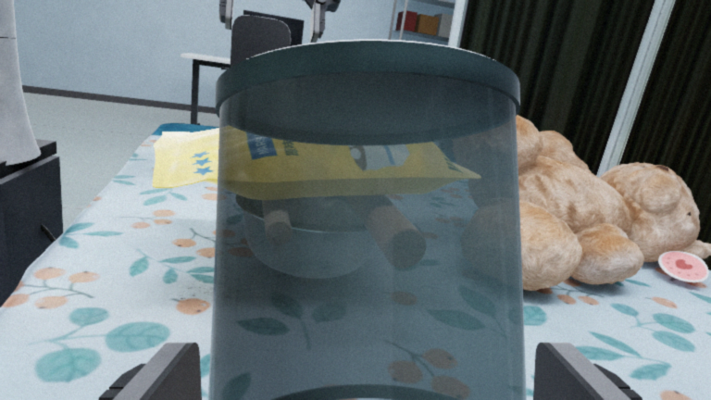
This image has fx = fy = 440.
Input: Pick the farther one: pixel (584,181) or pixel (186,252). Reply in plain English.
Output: In terms of distance to the camera, between pixel (584,181) and pixel (186,252) the larger belongs to pixel (584,181).
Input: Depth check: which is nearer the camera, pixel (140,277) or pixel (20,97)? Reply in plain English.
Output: Between pixel (20,97) and pixel (140,277), the nearer to the camera turns out to be pixel (140,277).
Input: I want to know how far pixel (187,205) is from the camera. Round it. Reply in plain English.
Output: The depth of pixel (187,205) is 51cm.
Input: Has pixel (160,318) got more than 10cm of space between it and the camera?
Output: Yes
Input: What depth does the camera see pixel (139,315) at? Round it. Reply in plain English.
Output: The range from the camera to pixel (139,315) is 30cm.
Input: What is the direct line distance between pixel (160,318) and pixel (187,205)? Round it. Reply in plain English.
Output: The segment joining pixel (160,318) and pixel (187,205) has a length of 23cm.
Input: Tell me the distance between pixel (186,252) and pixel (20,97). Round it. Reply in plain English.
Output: Measured point to point, pixel (186,252) and pixel (20,97) are 33cm apart.
